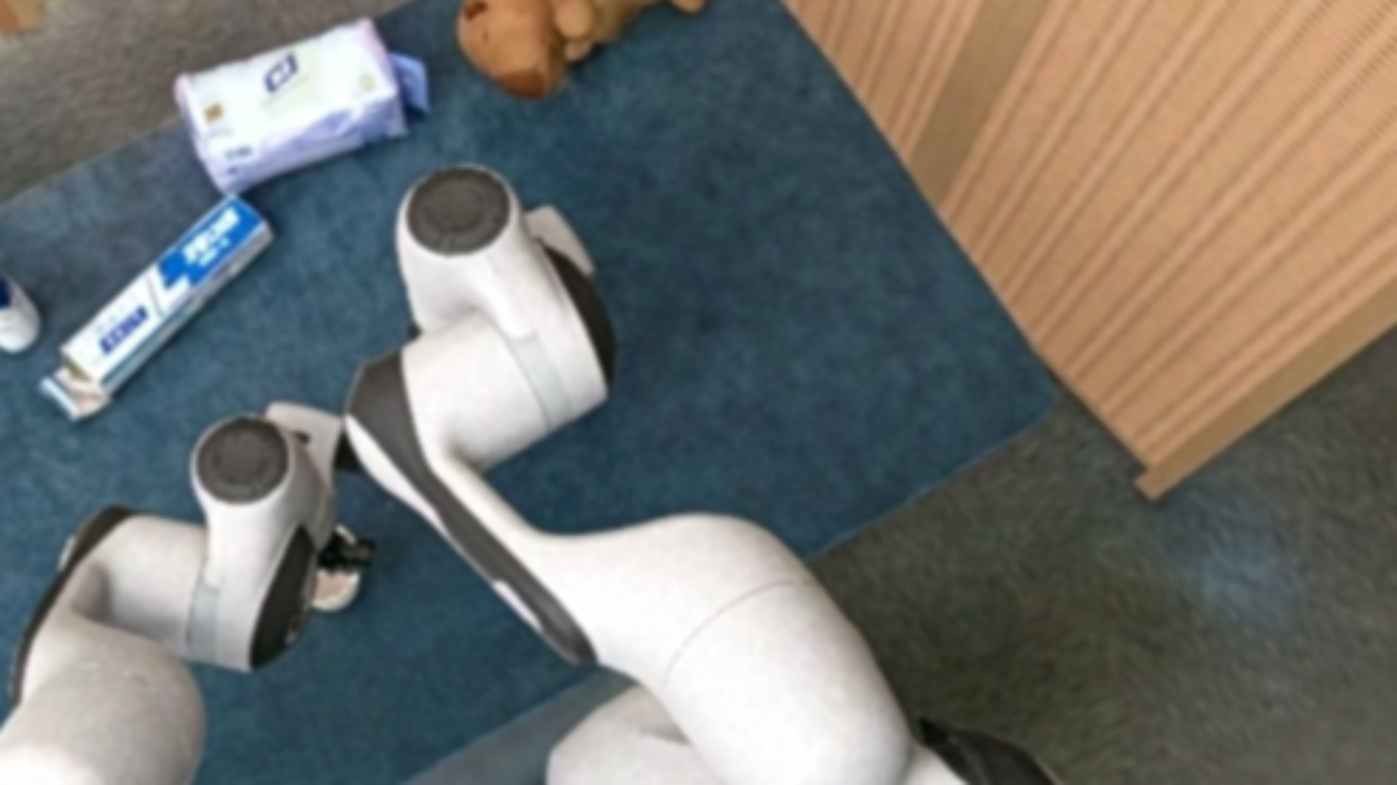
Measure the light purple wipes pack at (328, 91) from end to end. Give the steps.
True size: about 23.2 cm
Endpoints: (192, 139), (414, 62)
Size in the image = sqrt((414 - 192)^2 + (139 - 62)^2) = 235 px
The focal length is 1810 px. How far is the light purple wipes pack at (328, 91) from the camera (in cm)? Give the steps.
Depth = focal length * true size / size in the image = 1810 * 23.2 / 235 = 178.7 cm
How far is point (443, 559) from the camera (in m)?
1.71
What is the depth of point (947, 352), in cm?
174.8
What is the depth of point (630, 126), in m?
1.86
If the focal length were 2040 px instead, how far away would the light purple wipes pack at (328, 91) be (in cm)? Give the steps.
Depth = focal length * true size / size in the image = 2040 * 23.2 / 235 = 201.4 cm
